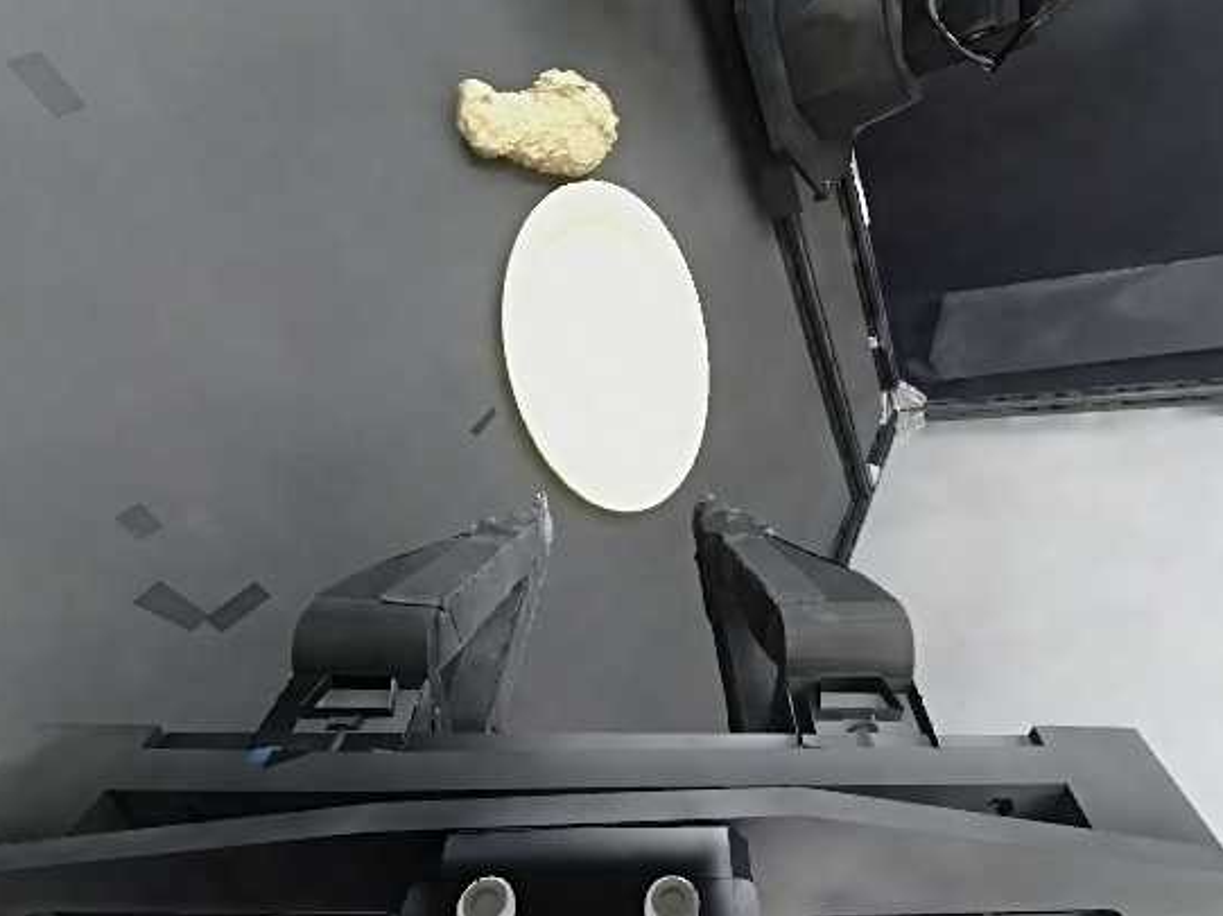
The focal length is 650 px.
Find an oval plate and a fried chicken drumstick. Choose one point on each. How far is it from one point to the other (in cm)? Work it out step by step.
Oval plate: pixel (593, 363), depth ~ 36.2 cm
Fried chicken drumstick: pixel (530, 125), depth ~ 29.3 cm
Difference across the image ~ 9.2 cm
Depth difference = 36.2 - 29.3 = 6.9 cm
Straight-line distance = sqrt(difference across the image**2 + depth difference**2) = sqrt(9.2**2 + 6.9**2) = 11.5 cm
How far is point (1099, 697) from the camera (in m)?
0.510
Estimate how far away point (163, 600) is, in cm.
20.2
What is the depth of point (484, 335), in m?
0.302
